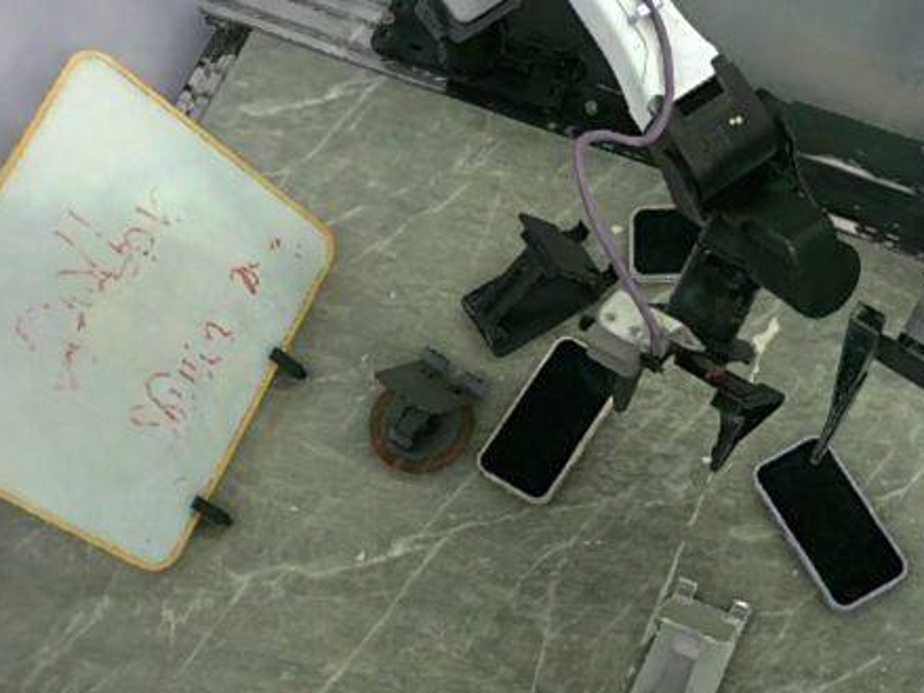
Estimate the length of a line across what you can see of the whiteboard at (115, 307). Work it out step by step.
Real size ≈ 35.1 cm
Edges: (14, 503), (207, 132)
Size in pixels = √((207 - 14)² + (503 - 132)²) = 418 px
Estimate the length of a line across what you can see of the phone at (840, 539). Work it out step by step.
Real size ≈ 15.1 cm
Edges: (784, 450), (876, 595)
Size in pixels = √((876 - 784)² + (595 - 450)²) = 172 px
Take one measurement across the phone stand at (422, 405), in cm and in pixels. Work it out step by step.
Real size ≈ 11.3 cm
Edges: (403, 471), (439, 353)
Size in pixels = √((439 - 403)² + (471 - 353)²) = 123 px
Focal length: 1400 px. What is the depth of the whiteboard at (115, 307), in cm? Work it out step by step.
Distance from the camera = focal length × real size / size in pixels = 1400 × 35.1 / 418 = 117.6 cm
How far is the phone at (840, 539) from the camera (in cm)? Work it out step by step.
Distance from the camera = focal length × real size / size in pixels = 1400 × 15.1 / 172 = 122.9 cm
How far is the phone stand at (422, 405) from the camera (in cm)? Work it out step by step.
Distance from the camera = focal length × real size / size in pixels = 1400 × 11.3 / 123 = 128.6 cm
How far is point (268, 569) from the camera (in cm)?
123.0
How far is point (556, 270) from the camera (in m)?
1.20
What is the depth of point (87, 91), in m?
1.12
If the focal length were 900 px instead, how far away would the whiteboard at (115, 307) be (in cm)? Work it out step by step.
Distance from the camera = focal length × real size / size in pixels = 900 × 35.1 / 418 = 75.6 cm
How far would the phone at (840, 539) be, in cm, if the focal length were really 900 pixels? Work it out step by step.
Distance from the camera = focal length × real size / size in pixels = 900 × 15.1 / 172 = 79.0 cm
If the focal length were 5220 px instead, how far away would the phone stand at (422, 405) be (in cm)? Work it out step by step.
Distance from the camera = focal length × real size / size in pixels = 5220 × 11.3 / 123 = 479.6 cm
